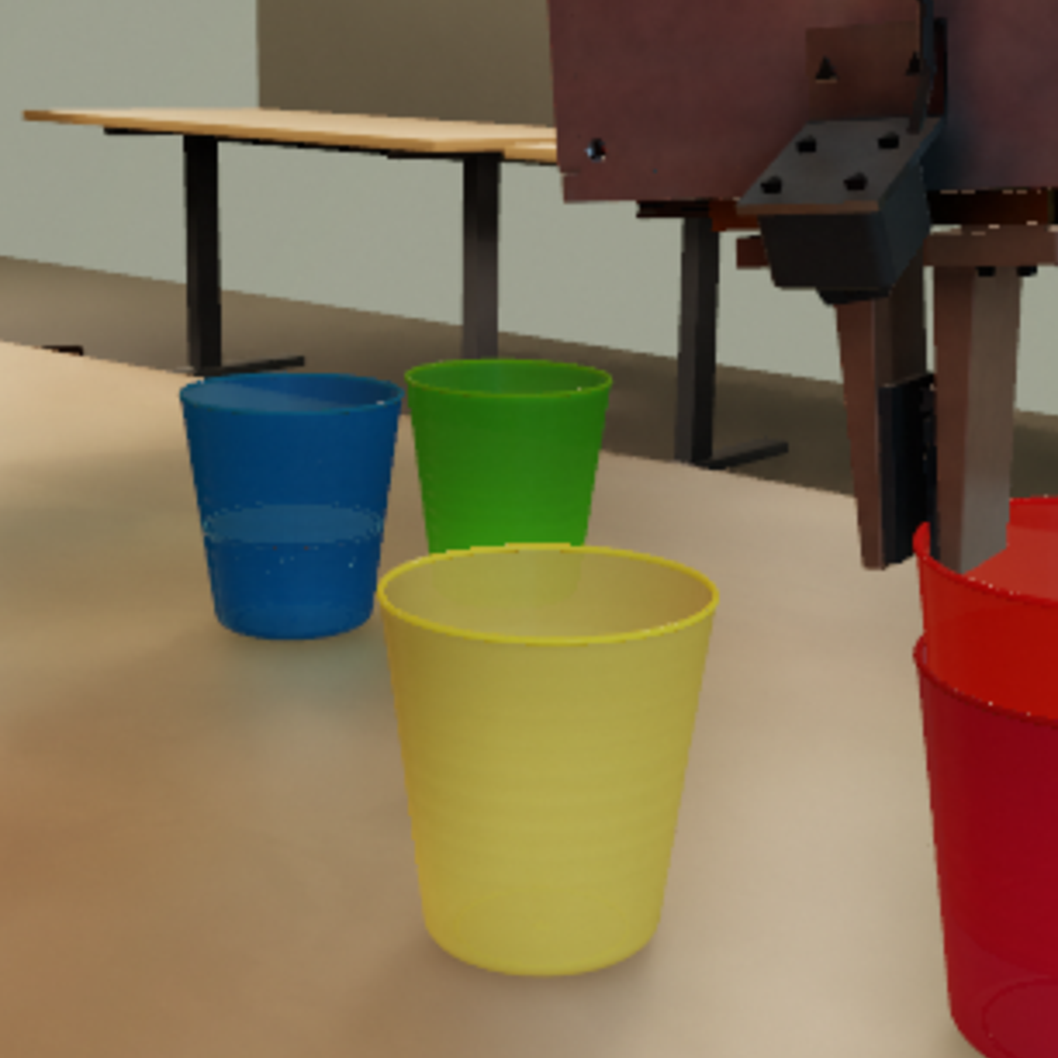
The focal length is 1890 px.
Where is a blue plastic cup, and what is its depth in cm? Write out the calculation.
Location: (312, 561)
Endpoints: (197, 506), (386, 506)
Apparent size = 386 - 197 = 189 px
True size ~ 6.2 cm
Depth = focal length * true size / apparent size = 1890 * 6.2 / 189 = 62.0 cm
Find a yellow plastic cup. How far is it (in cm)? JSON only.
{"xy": [537, 762], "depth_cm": 38.8}
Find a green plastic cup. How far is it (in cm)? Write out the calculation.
Location: (509, 444)
Endpoints: (415, 459), (601, 447)
Apparent size = sqrt((601 - 415)**2 + (459 - 447)**2) = 186 px
True size ~ 6.6 cm
Depth = focal length * true size / apparent size = 1890 * 6.6 / 186 = 67.1 cm
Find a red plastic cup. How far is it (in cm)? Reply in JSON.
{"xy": [1056, 862], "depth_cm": 35.2}
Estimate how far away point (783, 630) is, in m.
0.663
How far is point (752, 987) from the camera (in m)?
0.409
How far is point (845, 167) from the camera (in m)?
0.331
